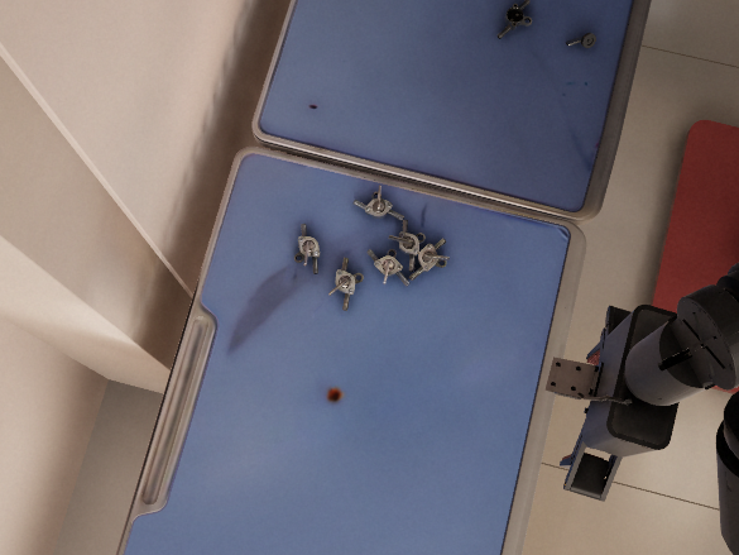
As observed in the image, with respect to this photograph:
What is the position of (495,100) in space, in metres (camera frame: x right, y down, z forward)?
(0.141, -0.197, 1.188)

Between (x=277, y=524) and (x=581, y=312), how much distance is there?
37.02 inches

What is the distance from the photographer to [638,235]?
1.919m

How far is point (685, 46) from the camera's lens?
200.3cm

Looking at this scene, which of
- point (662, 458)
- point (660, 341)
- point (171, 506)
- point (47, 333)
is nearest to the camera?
point (660, 341)

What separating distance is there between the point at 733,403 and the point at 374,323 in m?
0.510

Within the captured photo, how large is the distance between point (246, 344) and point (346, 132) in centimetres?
25.9

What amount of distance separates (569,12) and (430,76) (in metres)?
0.177

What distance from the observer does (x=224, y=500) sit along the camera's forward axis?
1099mm

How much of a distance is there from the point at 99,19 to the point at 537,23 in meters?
0.558

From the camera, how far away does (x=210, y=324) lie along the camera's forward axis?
113.9 centimetres

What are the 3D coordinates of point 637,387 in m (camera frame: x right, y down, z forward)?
(0.175, 0.072, 0.705)

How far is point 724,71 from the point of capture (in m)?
1.991

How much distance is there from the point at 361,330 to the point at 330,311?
1.56 inches

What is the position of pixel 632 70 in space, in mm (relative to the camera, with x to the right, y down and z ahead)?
(295, -233, 1201)

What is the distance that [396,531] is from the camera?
3.578 feet

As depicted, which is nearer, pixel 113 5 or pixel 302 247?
pixel 113 5

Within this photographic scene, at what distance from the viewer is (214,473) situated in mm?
1105

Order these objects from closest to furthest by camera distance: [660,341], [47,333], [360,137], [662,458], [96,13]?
[660,341] < [96,13] < [360,137] < [47,333] < [662,458]

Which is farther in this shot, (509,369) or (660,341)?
(509,369)

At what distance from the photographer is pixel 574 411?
6.061ft

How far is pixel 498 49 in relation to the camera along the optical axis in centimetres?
120.3

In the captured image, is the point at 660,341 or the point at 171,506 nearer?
the point at 660,341
